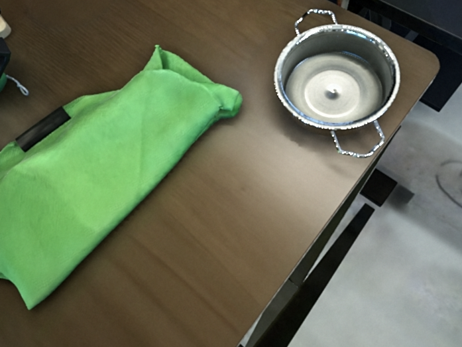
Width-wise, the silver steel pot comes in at 3.8 inches.
